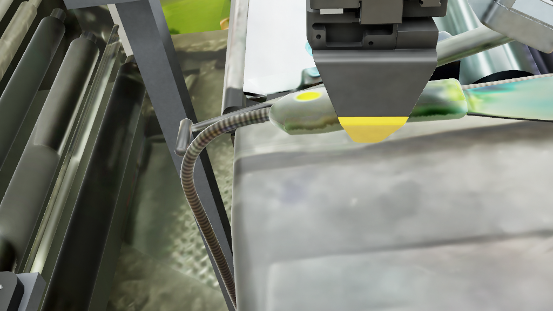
the spot at column 372, row 49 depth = 30.5 cm.
the spot at column 499, row 114 camera depth = 34.0 cm.
the spot at column 312, row 32 camera range = 30.0 cm.
closest to lens, the spot at column 498, row 106 or the spot at column 379, row 59 = The spot at column 379, row 59.
the spot at column 356, row 1 z-depth = 27.8 cm.
direct distance the spot at column 356, row 97–the spot at column 499, row 114 = 8.7 cm.
the spot at column 356, row 97 distance from viewpoint = 31.2 cm.
